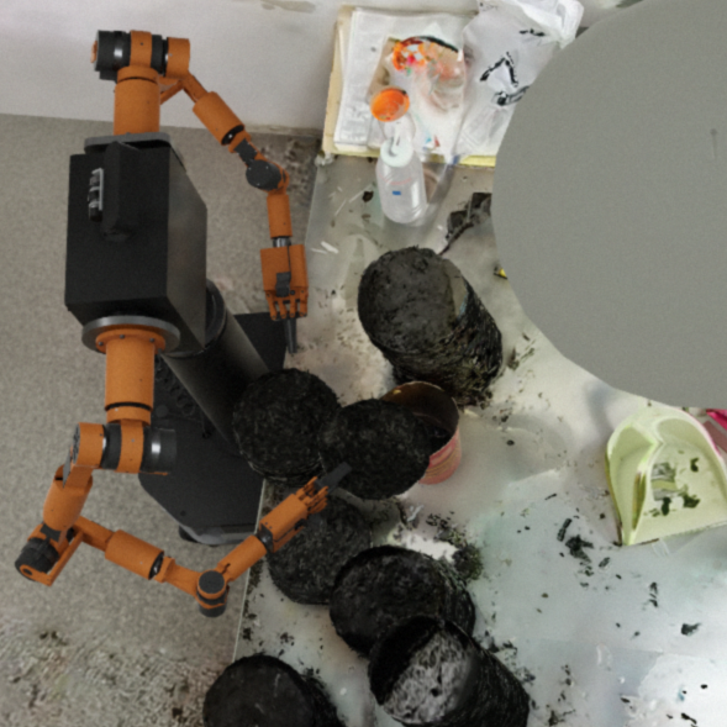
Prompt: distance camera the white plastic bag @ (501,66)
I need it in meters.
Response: around 4.87m

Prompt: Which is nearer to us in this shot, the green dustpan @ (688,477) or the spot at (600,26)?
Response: the spot at (600,26)

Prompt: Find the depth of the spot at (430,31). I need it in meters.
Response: around 4.96m

